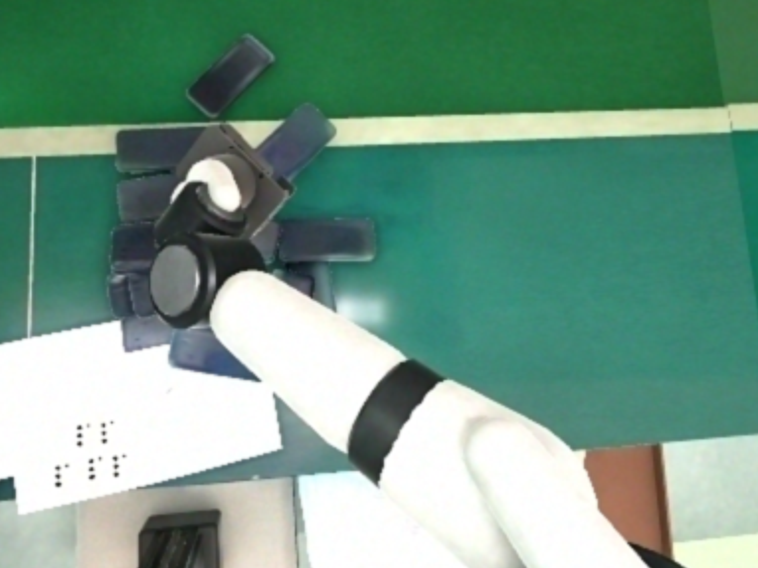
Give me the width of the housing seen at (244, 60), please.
0.055 m.
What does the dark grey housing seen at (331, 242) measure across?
0.054 m.
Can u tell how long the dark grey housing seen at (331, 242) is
0.117 m.
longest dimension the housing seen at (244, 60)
0.116 m.
